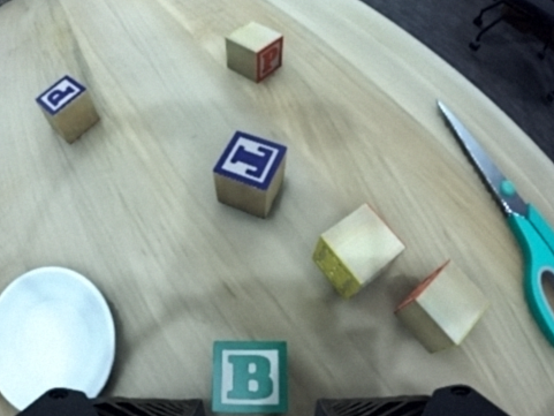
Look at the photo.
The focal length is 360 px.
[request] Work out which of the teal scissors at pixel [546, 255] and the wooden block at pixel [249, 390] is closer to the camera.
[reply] That would be the wooden block.
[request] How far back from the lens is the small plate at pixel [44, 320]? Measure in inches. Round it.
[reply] That's 6 inches.
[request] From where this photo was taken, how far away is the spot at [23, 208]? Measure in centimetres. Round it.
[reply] I'd estimate 19 centimetres.
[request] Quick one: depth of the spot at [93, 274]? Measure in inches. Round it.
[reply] The camera is 7 inches from the spot at [93, 274].
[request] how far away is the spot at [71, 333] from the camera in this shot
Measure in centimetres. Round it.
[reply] I'd say 16 centimetres.
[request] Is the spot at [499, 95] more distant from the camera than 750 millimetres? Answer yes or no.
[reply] Yes.
